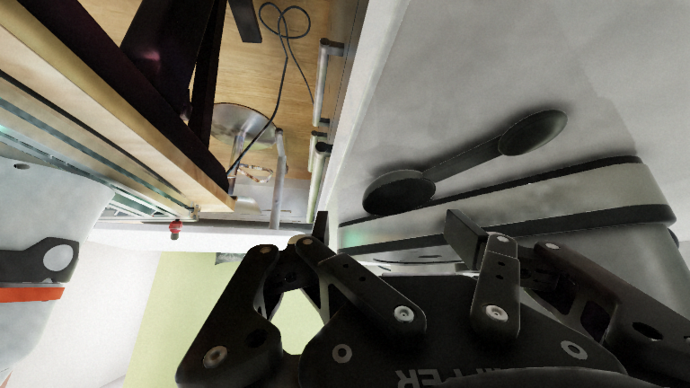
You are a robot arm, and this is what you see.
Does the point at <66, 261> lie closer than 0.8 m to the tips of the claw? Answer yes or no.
yes

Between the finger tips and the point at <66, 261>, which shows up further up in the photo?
In the photo, the finger tips appear further up.

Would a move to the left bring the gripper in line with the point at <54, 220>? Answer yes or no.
yes

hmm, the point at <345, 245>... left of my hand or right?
Left.

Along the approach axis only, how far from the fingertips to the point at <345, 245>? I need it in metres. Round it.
Estimated 0.08 m.

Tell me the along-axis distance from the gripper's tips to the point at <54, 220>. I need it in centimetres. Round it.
13 cm along the approach axis.

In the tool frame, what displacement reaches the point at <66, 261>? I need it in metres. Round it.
Go 0.41 m left, 0.12 m down and 0.12 m forward.

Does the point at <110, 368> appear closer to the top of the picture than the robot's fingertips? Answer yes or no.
No.

